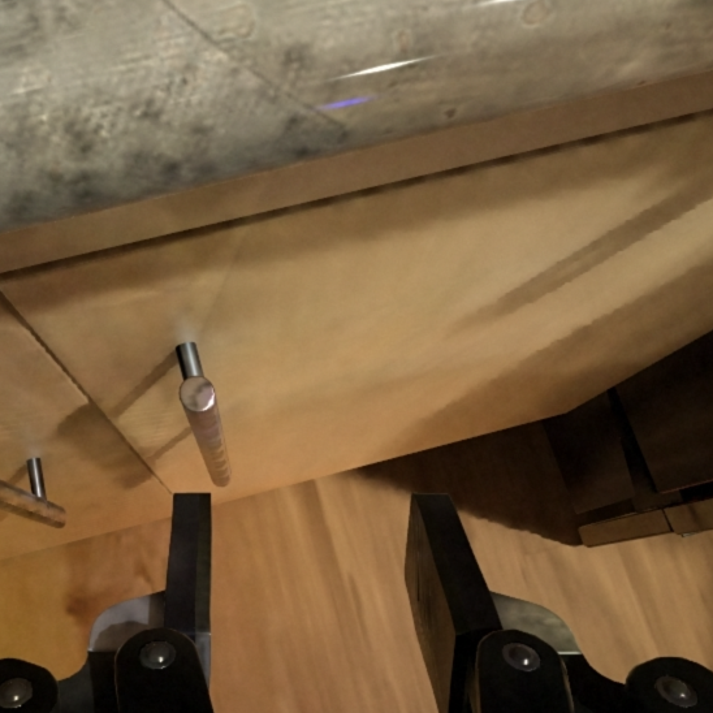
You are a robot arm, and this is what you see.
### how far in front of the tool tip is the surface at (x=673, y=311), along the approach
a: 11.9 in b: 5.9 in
a

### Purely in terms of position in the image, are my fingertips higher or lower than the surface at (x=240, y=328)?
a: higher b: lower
b

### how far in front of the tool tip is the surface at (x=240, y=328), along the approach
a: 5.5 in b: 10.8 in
a

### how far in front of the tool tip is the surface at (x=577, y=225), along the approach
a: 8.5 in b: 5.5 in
b

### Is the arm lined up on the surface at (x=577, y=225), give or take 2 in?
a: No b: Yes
a

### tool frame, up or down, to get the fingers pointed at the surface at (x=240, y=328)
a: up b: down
b

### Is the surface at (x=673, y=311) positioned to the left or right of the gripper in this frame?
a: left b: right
b

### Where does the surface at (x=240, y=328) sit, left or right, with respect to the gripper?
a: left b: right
a

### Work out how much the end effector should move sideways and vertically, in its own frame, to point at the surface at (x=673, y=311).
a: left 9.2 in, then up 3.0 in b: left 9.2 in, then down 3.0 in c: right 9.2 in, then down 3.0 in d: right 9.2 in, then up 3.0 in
c

